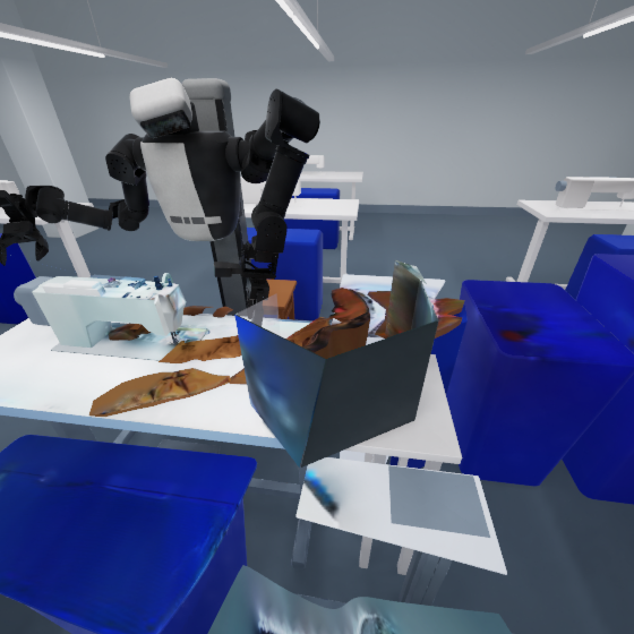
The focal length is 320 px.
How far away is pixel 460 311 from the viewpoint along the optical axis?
1.13 m

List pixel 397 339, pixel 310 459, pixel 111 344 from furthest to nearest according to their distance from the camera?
pixel 111 344 > pixel 310 459 > pixel 397 339

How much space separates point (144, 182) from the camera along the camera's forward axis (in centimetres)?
119.8

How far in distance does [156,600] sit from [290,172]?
0.92 m

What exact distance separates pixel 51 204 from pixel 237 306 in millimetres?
790

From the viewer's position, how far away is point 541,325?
1177 mm

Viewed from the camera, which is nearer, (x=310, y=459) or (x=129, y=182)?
(x=310, y=459)

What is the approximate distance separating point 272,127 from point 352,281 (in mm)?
730

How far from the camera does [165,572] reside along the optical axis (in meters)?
0.62

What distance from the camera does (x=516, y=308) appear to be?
1280 millimetres

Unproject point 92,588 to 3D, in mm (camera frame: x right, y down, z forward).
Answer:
(-418, 506, 602)

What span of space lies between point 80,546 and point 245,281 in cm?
105.6

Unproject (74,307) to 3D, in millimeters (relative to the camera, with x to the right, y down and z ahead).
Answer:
(-742, -29, 986)

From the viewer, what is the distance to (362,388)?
2.120 feet

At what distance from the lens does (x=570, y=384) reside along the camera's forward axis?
1.06m

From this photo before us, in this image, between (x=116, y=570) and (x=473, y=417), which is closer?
(x=116, y=570)

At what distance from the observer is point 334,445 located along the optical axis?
711mm
